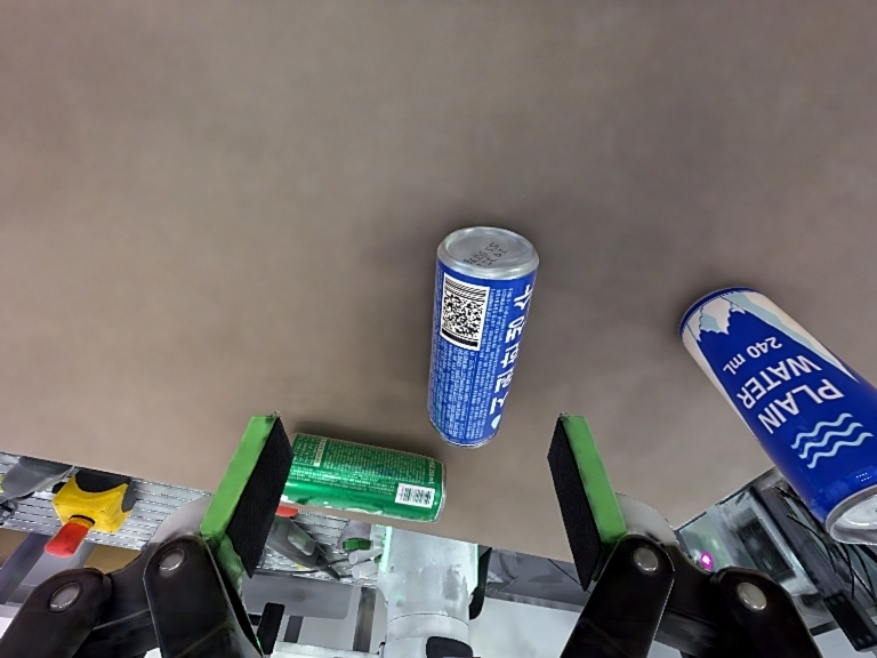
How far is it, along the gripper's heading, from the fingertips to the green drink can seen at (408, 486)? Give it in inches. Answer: 3.3 inches
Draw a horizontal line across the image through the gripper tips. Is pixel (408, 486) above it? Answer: no
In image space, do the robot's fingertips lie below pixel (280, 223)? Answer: yes
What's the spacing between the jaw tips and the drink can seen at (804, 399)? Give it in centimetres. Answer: 17.5 centimetres
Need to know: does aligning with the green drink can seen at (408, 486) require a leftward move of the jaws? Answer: yes
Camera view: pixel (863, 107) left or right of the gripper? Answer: right
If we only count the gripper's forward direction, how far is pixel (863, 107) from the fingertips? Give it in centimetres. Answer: 11.5 centimetres
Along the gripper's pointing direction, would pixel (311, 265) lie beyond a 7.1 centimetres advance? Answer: yes
